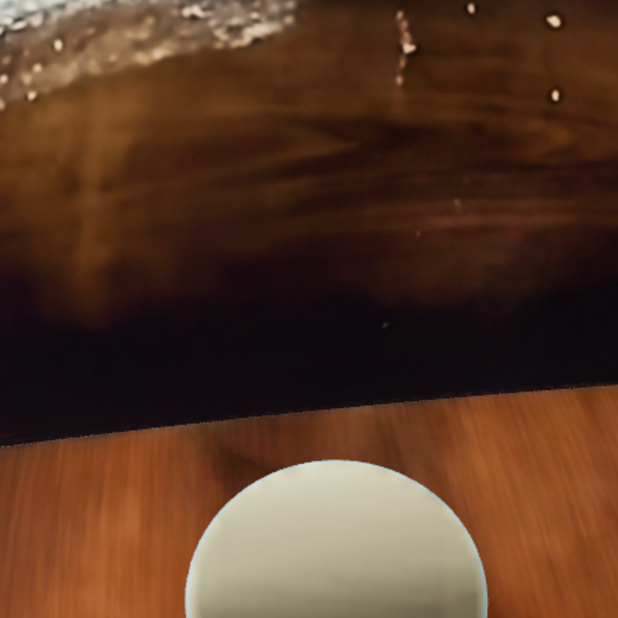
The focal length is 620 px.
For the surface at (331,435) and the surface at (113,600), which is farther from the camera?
surface at (331,435)

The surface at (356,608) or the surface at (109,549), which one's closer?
surface at (356,608)

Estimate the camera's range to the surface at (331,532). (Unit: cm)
14.8

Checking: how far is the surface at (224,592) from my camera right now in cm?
13.6

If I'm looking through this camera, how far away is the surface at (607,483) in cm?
28.1

